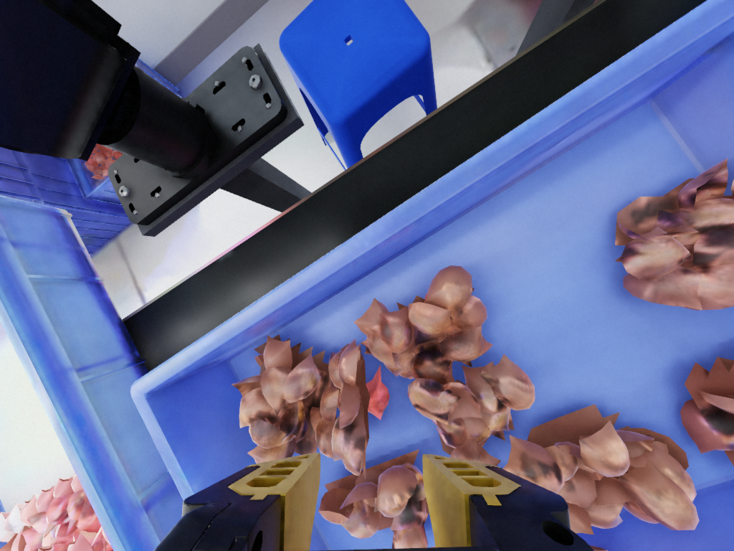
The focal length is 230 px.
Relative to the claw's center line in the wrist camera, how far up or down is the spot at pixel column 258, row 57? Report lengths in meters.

0.301 m up

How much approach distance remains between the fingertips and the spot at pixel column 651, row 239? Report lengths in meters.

0.005 m

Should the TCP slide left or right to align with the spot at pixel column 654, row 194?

right

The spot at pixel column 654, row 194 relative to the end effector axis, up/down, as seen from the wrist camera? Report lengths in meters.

0.159 m up

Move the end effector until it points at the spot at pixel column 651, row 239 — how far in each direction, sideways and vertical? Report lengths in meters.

0.169 m to the right, 0.122 m up

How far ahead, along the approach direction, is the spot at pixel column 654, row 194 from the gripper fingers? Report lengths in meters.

0.019 m

